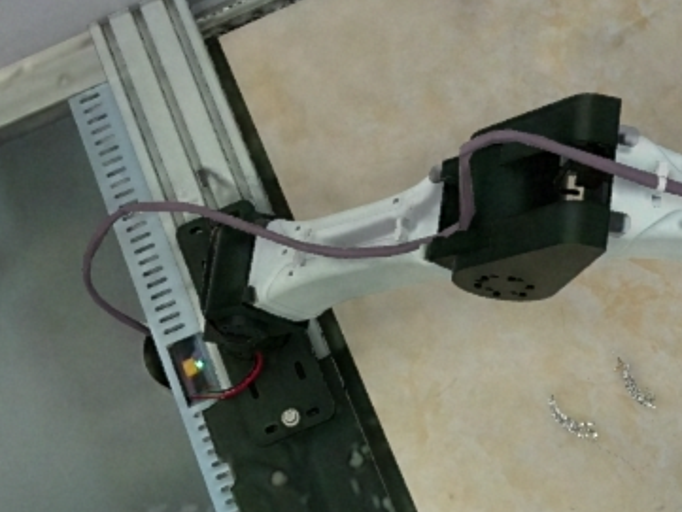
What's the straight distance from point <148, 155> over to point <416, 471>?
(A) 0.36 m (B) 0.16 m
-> A
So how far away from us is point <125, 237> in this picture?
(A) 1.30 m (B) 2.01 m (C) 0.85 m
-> A
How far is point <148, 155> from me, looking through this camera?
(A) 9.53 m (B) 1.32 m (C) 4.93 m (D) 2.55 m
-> B
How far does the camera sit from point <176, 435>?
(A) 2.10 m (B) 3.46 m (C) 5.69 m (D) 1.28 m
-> D
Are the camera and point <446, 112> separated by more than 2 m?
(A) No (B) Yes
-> A
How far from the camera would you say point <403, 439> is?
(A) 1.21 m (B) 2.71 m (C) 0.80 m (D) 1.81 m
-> A
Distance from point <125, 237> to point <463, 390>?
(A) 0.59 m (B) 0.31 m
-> B
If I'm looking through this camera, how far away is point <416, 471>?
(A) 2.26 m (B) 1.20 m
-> B
